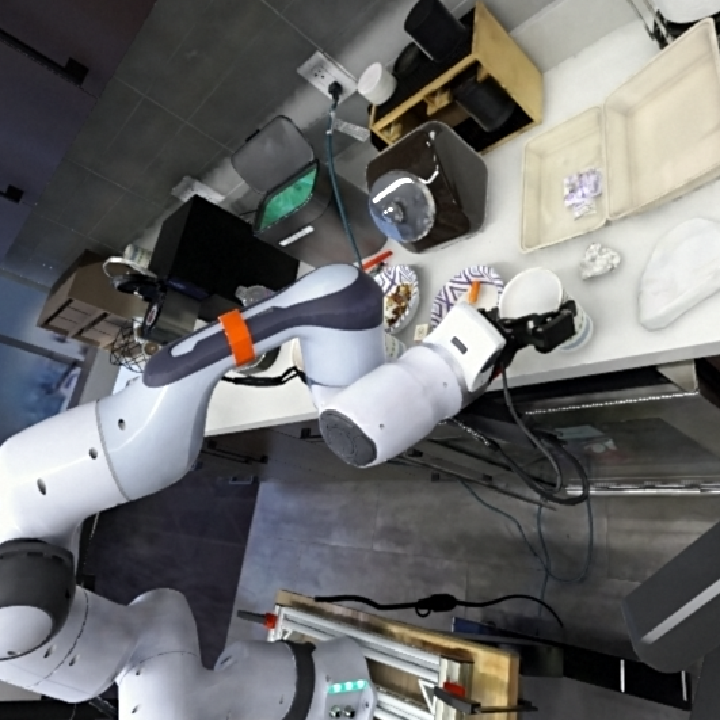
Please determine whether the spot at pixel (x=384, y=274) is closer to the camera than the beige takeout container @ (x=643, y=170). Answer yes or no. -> no
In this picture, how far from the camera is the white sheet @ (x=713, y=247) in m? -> 0.630 m
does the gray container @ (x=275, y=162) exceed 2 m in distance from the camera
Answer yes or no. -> no
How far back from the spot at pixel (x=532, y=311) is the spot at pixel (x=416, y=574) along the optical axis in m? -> 1.153 m
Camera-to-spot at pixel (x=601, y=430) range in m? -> 0.885 m
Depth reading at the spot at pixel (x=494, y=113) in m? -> 0.974 m
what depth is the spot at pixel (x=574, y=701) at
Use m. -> 1.405 m
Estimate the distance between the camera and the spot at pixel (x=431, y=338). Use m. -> 0.585 m
